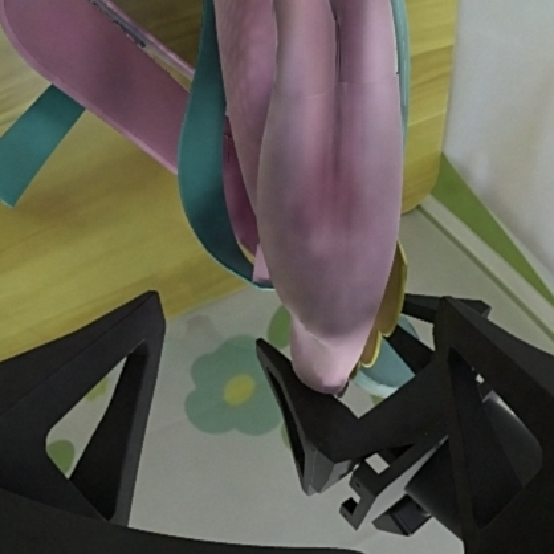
- Between the point at (183, 27) and the point at (522, 392), how far is it? Use cm. Answer in a sentence.
- I get 30.7 centimetres.
- Not the pixel distance, the real one: how far is the point at (359, 346) from the point at (45, 320)? Use cm. Answer in a sentence.
- They're about 42.0 centimetres apart.
- Please tell me the depth of the point at (146, 111) as seen from the camera. Use cm. Answer in a sentence.
- I'd say 17.7 centimetres.
- Report the depth value at the point at (84, 300). Use cm. Tell me briefly.
- Somewhere near 43.3 centimetres.
- depth check: the point at (45, 320) vs the point at (522, 392), which is farther
Answer in a sentence.
- The point at (45, 320) is more distant.
